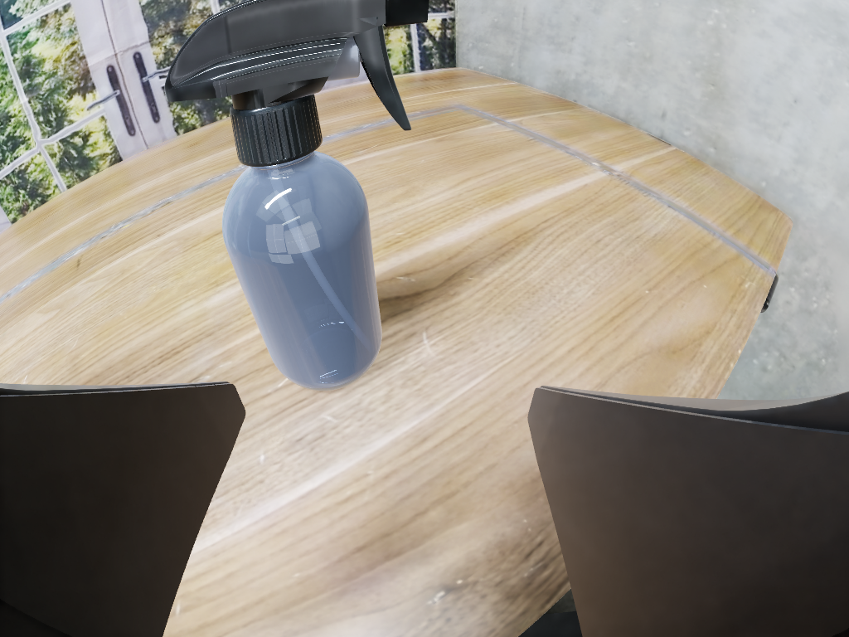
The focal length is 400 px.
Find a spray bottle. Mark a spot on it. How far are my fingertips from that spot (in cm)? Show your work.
Where the fingertips would meet: pixel (380, 402), depth ~ 9.4 cm
Spray bottle: pixel (302, 255), depth ~ 13.3 cm
Ahead = object depth - fingertip depth = 13.3 - 9.4 = 3.9 cm
Right of the fingertips ~ -3.2 cm
Down from the fingertips ~ -4.2 cm
Total distance = sqrt(ahead**2 + right**2 + down**2) = sqrt(3.9**2 + (-3.2)**2 + (-4.2)**2) = 6.6 cm
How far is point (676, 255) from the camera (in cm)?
29.2
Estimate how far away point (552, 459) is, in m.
0.076
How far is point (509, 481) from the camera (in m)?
0.170
